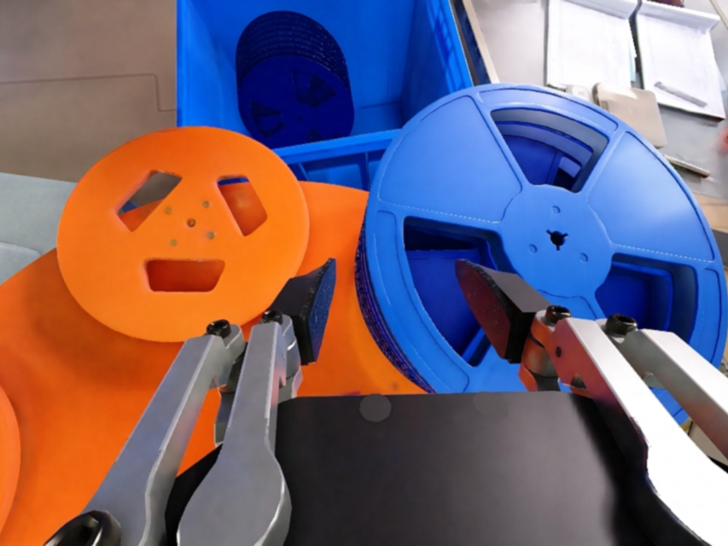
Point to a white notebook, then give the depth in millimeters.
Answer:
(665, 31), 624 millimeters

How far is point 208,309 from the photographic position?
29.3cm

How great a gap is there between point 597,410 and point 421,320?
145 millimetres

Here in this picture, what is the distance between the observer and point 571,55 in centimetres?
57.2

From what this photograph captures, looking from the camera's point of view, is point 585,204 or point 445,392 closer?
point 445,392

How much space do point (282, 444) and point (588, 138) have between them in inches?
14.83

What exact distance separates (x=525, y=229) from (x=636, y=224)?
11.3cm

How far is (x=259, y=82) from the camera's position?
65.8cm

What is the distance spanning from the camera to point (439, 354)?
0.599ft

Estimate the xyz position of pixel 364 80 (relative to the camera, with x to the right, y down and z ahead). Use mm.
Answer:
(4, -641, 849)

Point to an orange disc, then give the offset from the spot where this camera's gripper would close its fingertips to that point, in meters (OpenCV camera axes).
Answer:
[254, 267], offset (-0.148, -0.002, 0.174)

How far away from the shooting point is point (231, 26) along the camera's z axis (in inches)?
25.98

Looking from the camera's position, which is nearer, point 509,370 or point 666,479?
point 666,479

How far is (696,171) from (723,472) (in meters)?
0.87

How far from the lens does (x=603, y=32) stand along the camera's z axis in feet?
1.97

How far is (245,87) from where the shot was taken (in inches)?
26.20

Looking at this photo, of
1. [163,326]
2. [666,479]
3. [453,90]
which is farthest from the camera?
[453,90]

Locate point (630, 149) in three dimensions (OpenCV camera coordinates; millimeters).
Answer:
(265, -122, 248)

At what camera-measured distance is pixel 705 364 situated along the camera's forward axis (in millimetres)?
43

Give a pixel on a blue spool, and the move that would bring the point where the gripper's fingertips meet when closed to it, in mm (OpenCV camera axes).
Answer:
(638, 200), offset (242, -64, 99)
